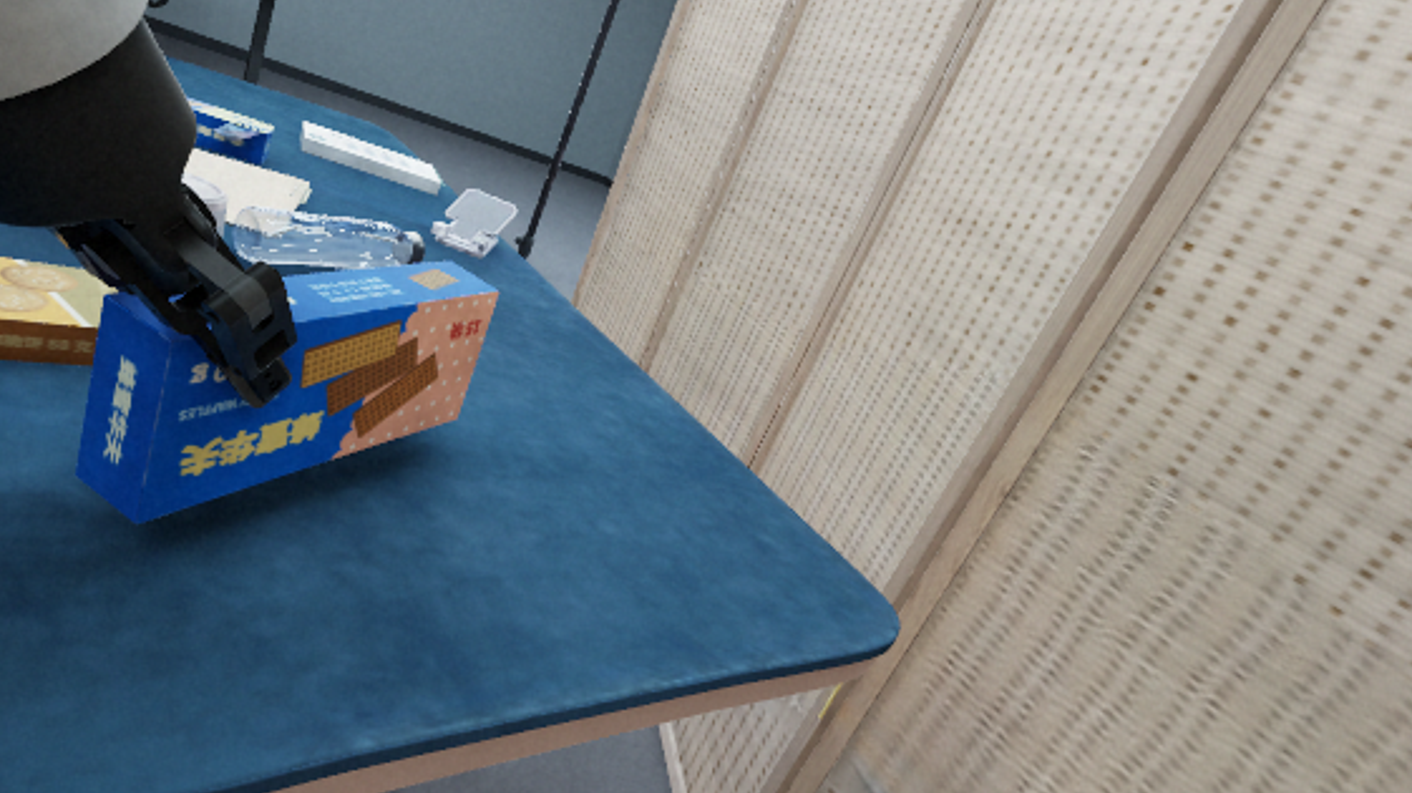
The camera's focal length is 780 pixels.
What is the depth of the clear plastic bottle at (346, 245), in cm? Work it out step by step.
True size ~ 16.1 cm
Opposite edges: (234, 230), (412, 254)
Size in pixels = sqrt((412 - 234)**2 + (254 - 230)**2) = 180 px
Depth = focal length * true size / size in pixels = 780 * 16.1 / 180 = 69.8 cm
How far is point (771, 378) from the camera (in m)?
1.394
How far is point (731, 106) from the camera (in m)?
1.687
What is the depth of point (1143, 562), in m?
0.770
